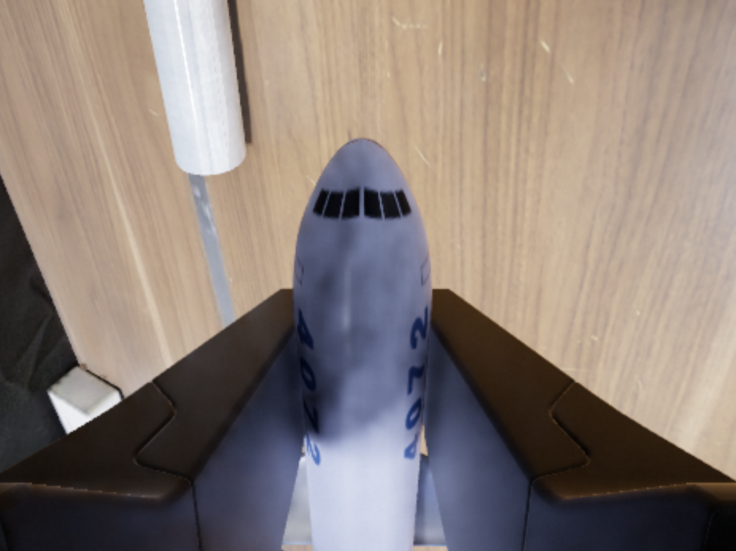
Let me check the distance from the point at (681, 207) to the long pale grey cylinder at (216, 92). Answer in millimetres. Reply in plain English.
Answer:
Just about 251 millimetres.
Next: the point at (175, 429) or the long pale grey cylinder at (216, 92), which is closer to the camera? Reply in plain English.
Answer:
The point at (175, 429) is closest.
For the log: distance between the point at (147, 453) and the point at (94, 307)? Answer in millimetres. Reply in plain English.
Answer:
That's roughly 737 millimetres.
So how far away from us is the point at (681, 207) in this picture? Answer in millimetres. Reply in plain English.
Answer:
Looks like 334 millimetres.
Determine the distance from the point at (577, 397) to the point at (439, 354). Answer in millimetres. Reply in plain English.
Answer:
The distance is about 20 millimetres.
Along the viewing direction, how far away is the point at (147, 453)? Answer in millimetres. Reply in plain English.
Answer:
59 millimetres from the camera.
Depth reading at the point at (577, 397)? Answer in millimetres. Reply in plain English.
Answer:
Estimated at 69 millimetres.
